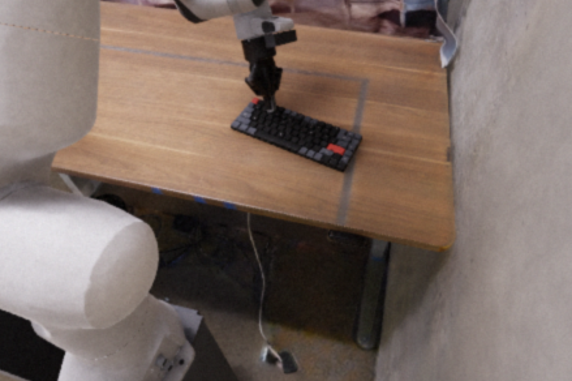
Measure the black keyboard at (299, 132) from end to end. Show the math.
True size ≈ 30.4 cm
Edge pixels: (242, 110), (354, 154)
Size in the image = √((354 - 242)² + (154 - 110)²) = 120 px
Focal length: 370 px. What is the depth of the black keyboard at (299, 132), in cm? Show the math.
Distance = focal length × true size / size in the image = 370 × 30.4 / 120 = 93.7 cm
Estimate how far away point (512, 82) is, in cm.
59.9
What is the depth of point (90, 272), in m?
0.285
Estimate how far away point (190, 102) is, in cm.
99.6
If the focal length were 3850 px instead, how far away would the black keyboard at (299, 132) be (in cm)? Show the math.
Distance = focal length × true size / size in the image = 3850 × 30.4 / 120 = 975.3 cm
